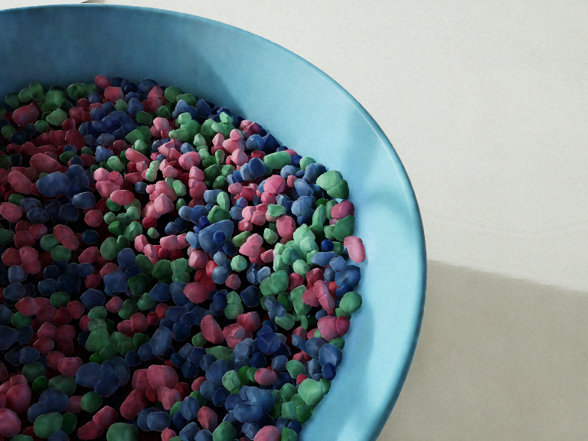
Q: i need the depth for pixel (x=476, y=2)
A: around 33.5 cm
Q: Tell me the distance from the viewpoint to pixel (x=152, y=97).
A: around 17.9 cm
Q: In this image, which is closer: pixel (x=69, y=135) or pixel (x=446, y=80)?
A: pixel (x=69, y=135)
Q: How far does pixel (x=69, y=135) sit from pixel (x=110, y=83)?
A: around 2.6 cm
